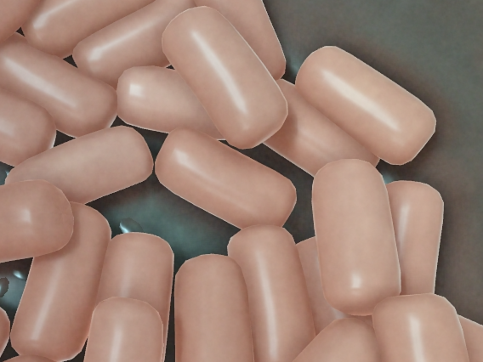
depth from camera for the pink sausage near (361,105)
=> 16.8 centimetres
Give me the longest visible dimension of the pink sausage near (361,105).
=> 3.8 centimetres
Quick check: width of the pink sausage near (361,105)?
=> 1.8 centimetres
